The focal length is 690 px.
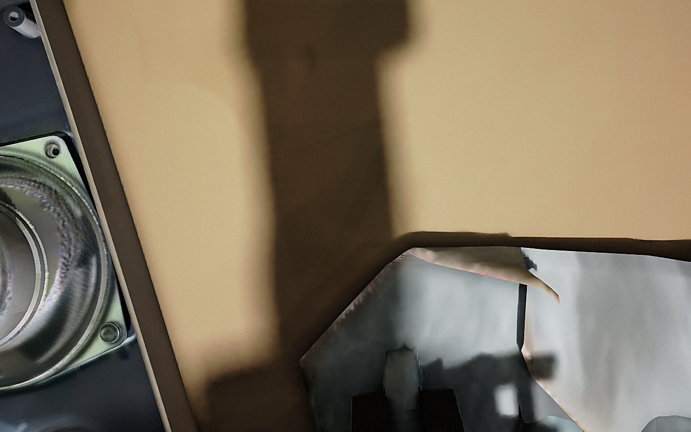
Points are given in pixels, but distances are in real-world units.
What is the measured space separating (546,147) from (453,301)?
51mm

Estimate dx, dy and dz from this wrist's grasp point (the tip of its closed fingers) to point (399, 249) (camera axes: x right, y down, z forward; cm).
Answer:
(0.0, -3.8, 1.6)

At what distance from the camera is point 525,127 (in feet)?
0.636

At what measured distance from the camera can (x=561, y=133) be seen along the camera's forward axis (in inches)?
7.62

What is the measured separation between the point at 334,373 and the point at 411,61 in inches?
3.52

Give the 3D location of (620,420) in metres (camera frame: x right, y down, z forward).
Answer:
(0.074, 0.055, 0.185)

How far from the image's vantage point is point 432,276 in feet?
0.607

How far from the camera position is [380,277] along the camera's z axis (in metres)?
0.185

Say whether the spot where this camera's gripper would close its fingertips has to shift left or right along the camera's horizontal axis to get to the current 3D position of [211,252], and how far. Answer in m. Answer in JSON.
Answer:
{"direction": "left", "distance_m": 0.053}

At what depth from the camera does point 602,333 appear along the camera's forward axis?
0.599 ft

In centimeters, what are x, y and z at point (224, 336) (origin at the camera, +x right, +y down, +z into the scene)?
(-3.4, 3.4, 19.5)

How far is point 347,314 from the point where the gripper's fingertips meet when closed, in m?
0.026

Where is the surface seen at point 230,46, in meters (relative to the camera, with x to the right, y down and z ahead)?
(-0.033, -0.049, 0.196)

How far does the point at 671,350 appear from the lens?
0.180 meters

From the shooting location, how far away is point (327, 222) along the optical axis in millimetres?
195

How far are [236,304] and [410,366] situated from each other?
5.5 cm

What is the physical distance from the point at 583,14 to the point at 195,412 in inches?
6.21

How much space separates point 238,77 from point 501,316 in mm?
100

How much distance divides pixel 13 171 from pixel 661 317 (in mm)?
176

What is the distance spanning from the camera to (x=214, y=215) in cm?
19.6

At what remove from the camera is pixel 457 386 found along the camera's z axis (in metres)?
0.183
